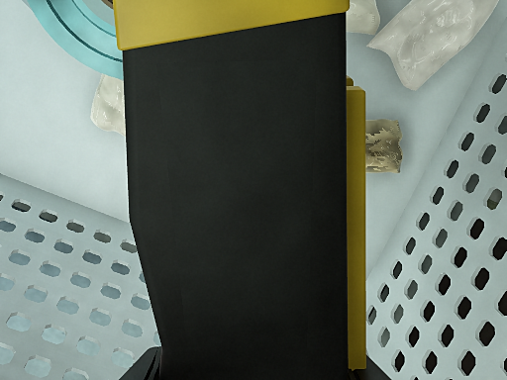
the crumpled packet near (428, 31) depth estimate ... 21.5 cm.
the crumpled packet near (428, 31) left-right relation to gripper ... Right.
